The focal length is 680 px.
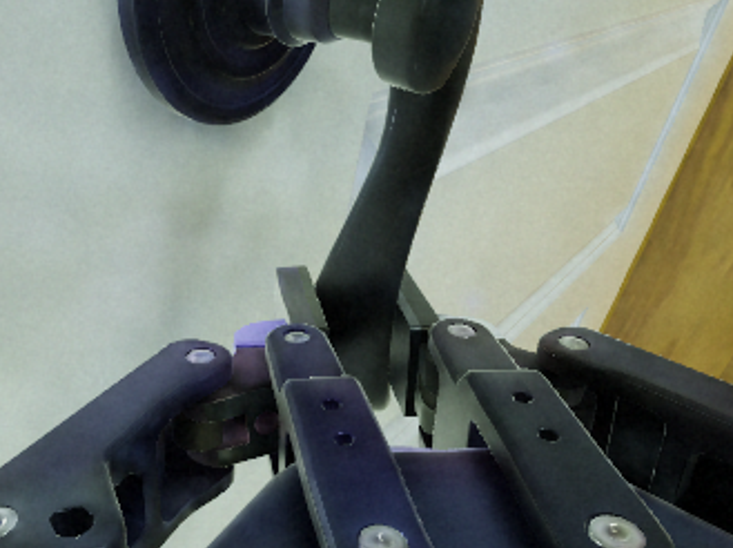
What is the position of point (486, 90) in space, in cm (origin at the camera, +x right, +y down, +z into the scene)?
(5.2, -8.5, 33.3)

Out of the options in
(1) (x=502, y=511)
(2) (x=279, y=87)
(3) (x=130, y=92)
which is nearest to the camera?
(1) (x=502, y=511)

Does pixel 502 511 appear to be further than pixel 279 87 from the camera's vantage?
No

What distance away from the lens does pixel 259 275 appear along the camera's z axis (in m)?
0.212

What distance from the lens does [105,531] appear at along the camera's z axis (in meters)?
0.077

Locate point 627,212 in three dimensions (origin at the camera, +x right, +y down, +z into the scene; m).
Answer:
(0.274, -0.066, 0.818)

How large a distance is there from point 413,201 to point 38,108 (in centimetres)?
7.6

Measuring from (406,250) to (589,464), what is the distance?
6.6 cm

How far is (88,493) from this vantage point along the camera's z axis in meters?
0.082

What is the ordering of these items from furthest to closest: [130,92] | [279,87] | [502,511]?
1. [279,87]
2. [130,92]
3. [502,511]

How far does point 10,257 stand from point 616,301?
106.1 cm

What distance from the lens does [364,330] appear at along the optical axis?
6.09 inches

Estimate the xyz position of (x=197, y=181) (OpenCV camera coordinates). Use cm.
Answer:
(-4.3, -2.3, 16.7)

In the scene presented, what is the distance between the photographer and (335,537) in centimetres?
7.5

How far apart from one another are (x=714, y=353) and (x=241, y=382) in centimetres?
105.4

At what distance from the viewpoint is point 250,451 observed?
0.124 meters

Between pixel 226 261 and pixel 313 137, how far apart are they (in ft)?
0.150

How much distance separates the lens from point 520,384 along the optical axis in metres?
0.109

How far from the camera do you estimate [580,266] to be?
0.728m

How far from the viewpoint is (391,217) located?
147 millimetres

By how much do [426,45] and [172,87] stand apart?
5.3cm

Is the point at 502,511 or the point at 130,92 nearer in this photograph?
the point at 502,511
